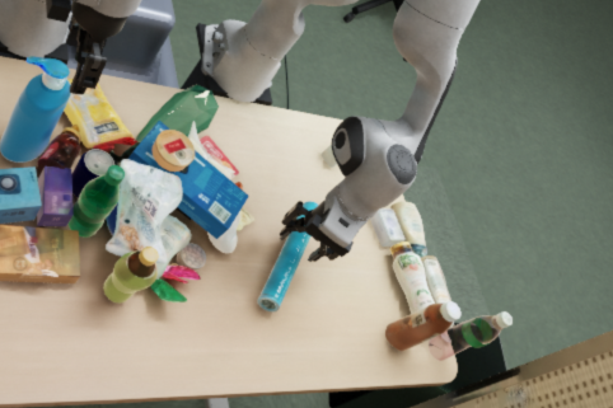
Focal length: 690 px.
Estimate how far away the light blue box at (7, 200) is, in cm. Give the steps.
Real size ≈ 9.2 cm
Edges: (5, 169), (10, 222)
Apparent size = √((10 - 5)² + (222 - 169)²) = 53 px
Distance from the camera = focal length × real size / apparent size = 690 × 9.2 / 53 = 119.8 cm
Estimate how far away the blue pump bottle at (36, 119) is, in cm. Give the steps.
Real size ≈ 7.7 cm
Edges: (14, 109), (54, 127)
Apparent size = √((54 - 14)² + (127 - 109)²) = 44 px
Distance from the camera = focal length × real size / apparent size = 690 × 7.7 / 44 = 120.8 cm
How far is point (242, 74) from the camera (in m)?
1.562
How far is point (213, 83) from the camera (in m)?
1.593
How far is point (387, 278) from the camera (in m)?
1.588
